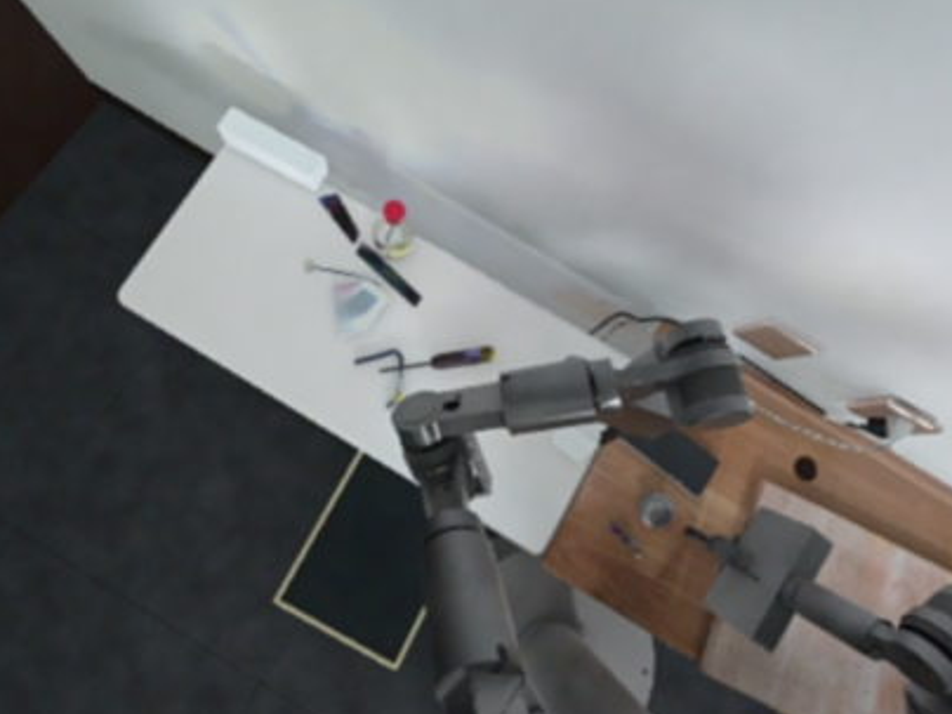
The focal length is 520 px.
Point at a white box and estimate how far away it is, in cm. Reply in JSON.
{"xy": [305, 163], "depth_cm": 89.9}
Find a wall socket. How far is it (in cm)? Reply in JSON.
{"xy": [863, 406], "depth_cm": 83.8}
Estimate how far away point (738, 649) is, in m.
0.838
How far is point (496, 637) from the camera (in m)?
0.409
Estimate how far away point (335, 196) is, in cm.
94.2
